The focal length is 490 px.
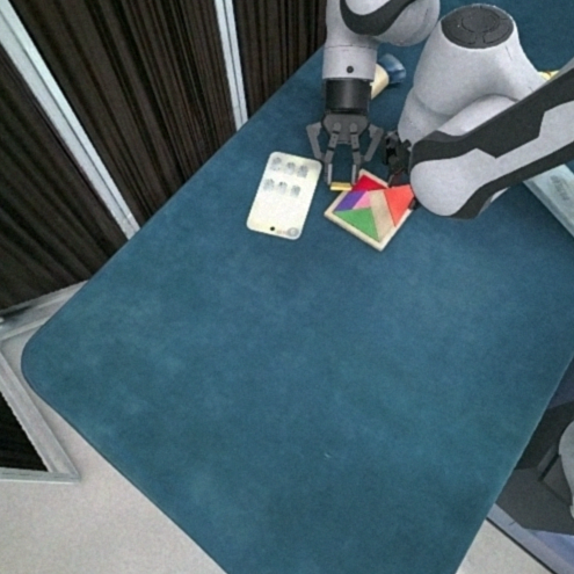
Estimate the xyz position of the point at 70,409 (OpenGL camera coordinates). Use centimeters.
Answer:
(-32.8, -18.6, -74.1)

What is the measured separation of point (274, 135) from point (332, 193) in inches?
6.74

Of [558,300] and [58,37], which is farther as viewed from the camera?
[58,37]

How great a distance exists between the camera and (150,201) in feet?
4.534

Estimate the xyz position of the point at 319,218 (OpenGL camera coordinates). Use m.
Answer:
(0.058, 0.121, -0.862)

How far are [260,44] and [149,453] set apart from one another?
3.892ft

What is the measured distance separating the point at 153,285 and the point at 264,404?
273 millimetres

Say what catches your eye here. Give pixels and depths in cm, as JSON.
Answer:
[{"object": "cream card", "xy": [290, 188], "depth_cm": 88.6}]

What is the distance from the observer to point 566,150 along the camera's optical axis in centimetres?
37.2

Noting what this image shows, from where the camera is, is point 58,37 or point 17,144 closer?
point 58,37

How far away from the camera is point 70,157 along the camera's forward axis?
102.9 centimetres

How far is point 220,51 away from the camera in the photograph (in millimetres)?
1339

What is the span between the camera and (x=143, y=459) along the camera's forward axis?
711 mm

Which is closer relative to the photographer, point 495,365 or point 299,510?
point 299,510

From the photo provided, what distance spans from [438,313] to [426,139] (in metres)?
0.370

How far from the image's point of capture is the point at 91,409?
74.0 cm

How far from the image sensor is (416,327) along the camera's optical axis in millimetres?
780

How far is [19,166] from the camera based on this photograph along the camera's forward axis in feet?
3.277
